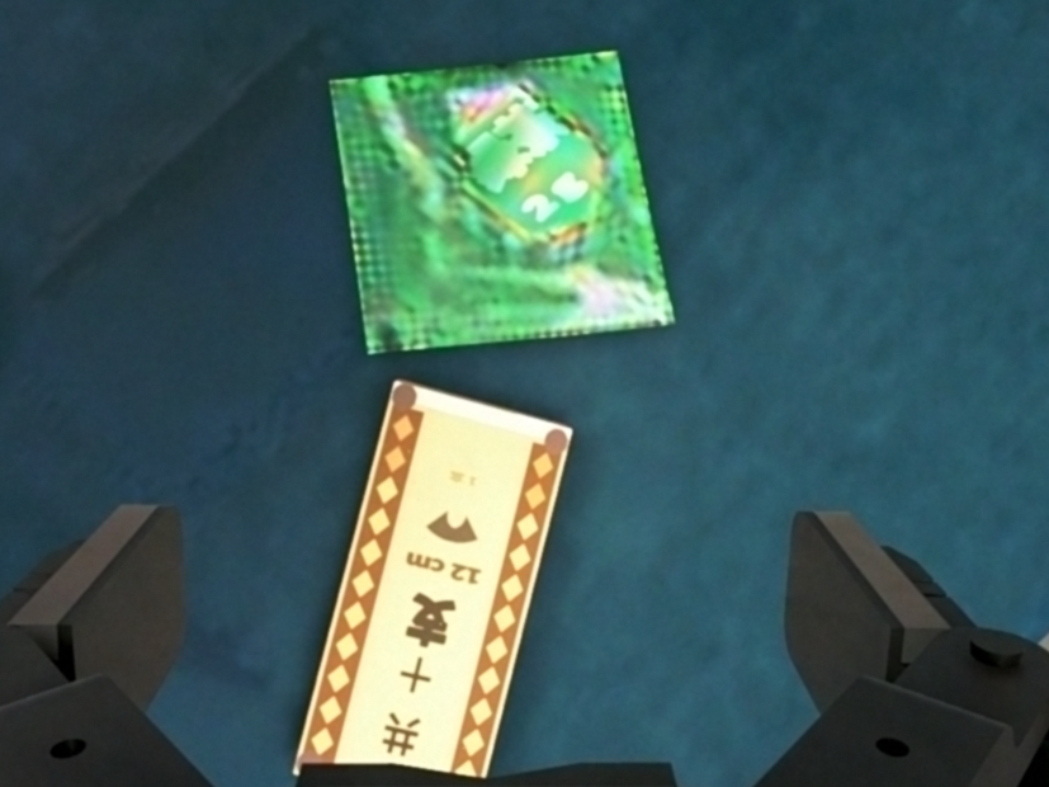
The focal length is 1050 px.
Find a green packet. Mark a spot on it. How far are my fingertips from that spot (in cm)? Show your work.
Where the fingertips would meet: pixel (491, 554), depth ≈ 15.4 cm
Green packet: pixel (509, 160), depth ≈ 33.0 cm
Forward = object depth − fingertip depth = 33.0 − 15.4 = 17.6 cm
Right of the fingertips ≈ -0.3 cm
Down from the fingertips ≈ -8.8 cm
Straight-line distance = √(forward² + right² + down²) = √(17.6² + (-0.3)² + (-8.8)²) = 19.7 cm
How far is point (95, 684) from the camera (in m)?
0.085
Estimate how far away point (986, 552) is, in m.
0.349
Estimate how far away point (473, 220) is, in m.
0.329
